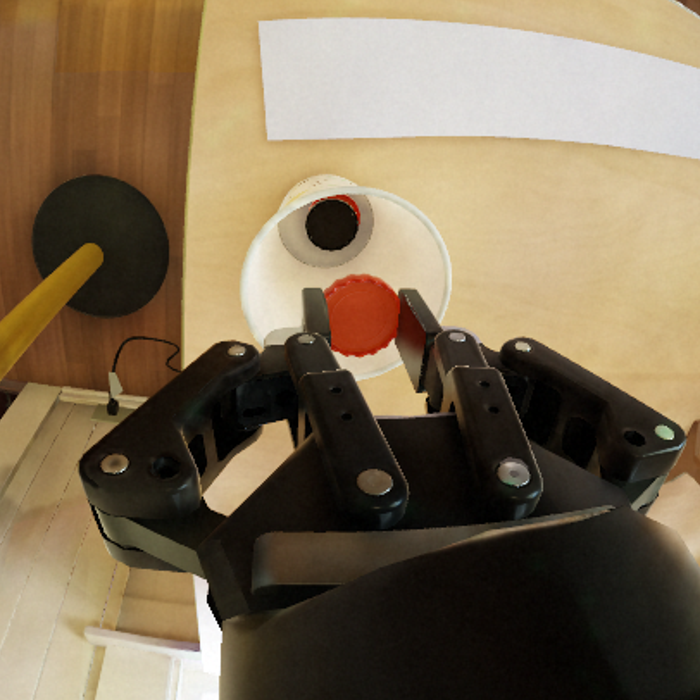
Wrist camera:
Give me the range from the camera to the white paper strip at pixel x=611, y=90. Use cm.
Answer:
Maybe 26.4 centimetres.
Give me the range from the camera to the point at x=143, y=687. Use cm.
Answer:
Maybe 57.1 centimetres.
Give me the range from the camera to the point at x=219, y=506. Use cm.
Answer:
Maybe 40.7 centimetres.
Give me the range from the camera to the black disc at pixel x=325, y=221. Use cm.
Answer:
Maybe 27.2 centimetres.
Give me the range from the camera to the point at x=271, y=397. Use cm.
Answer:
Maybe 12.3 centimetres.
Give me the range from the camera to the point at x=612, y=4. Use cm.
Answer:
Maybe 23.4 centimetres.
